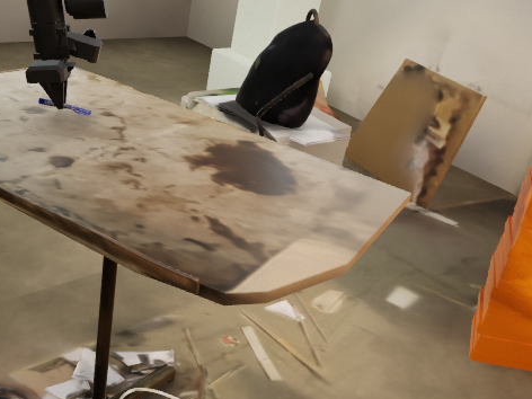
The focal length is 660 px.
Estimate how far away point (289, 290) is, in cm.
85.8
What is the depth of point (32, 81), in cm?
109.1
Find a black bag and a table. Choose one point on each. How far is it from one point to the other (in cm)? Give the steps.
Black bag: pixel (289, 94), depth ≈ 241.7 cm
Table: pixel (212, 204), depth ≈ 101.9 cm
Offset in the image plane ≈ 42.3 cm
Depth offset = 241.7 − 101.9 = 139.8 cm
Distance = √(offset in the image plane² + depth offset²) = √(42.3² + 139.8²) = 146.1 cm
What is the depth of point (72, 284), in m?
1.968
